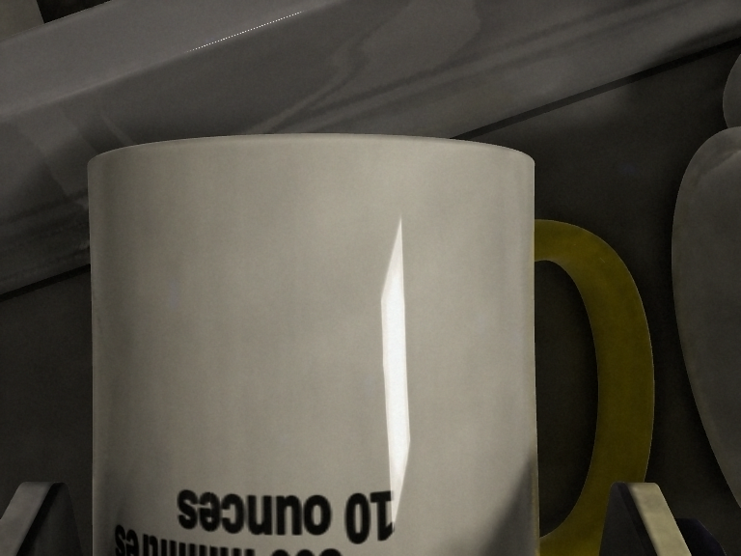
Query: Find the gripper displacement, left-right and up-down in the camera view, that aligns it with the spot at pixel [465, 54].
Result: right: 0.02m / up: 0.06m
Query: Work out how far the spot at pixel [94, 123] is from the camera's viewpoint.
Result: 0.14m
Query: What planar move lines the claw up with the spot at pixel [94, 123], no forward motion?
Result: left: 0.04m / up: 0.06m
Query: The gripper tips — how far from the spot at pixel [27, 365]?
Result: 0.09m
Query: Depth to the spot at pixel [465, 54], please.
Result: 0.17m
